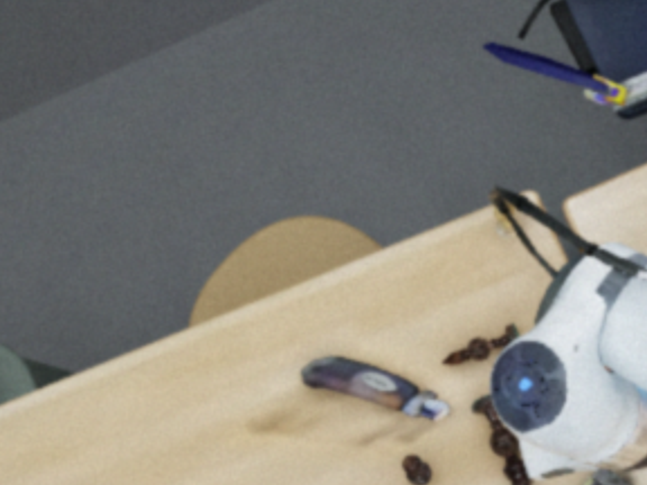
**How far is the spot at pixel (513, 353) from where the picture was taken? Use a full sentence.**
As far as I can tell, the spot at pixel (513, 353) is 0.96 m from the camera.

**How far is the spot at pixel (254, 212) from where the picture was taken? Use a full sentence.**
As far as I can tell, the spot at pixel (254, 212) is 2.68 m from the camera.

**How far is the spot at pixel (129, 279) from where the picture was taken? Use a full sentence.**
As far as I can tell, the spot at pixel (129, 279) is 2.70 m from the camera.

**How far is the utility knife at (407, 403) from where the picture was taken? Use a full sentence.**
As far as I can tell, the utility knife at (407, 403) is 1.38 m from the camera.

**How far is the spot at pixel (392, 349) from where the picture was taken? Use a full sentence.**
As far as I can tell, the spot at pixel (392, 349) is 1.42 m from the camera.

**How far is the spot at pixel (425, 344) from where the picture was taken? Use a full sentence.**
As far as I can tell, the spot at pixel (425, 344) is 1.41 m from the camera.

